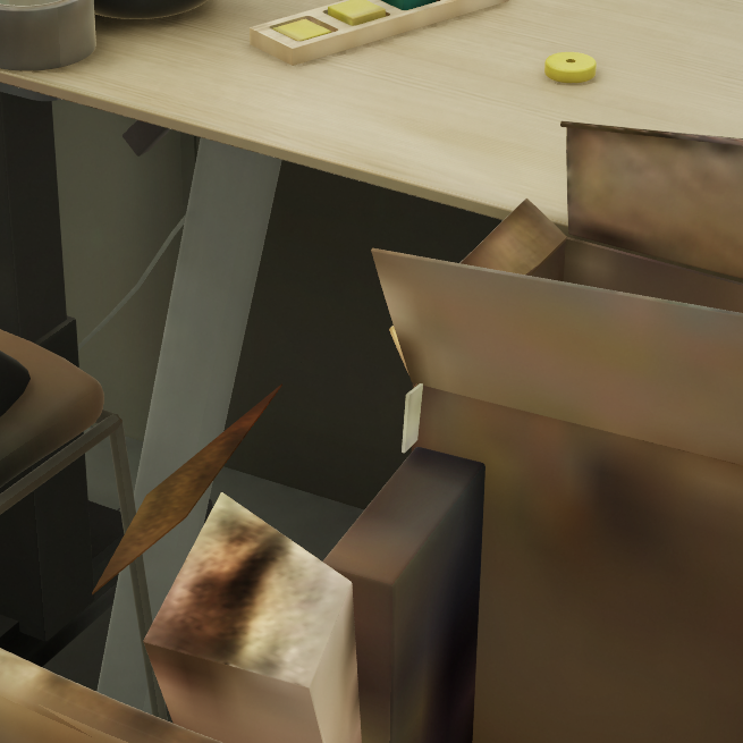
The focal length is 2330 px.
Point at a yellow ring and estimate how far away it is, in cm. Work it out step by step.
Position in the image: (577, 61)
Opposite edges: (544, 67), (596, 67)
Span in pixels = 596 - 544 = 52 px
Physical span ≈ 3.8 cm
Depth = focal length * physical span / span in pixels = 2330 * 3.8 / 52 = 170.3 cm
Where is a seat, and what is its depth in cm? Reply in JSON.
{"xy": [81, 396], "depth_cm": 182.2}
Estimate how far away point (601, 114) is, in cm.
164.8
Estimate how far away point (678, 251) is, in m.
1.46
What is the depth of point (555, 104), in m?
1.66
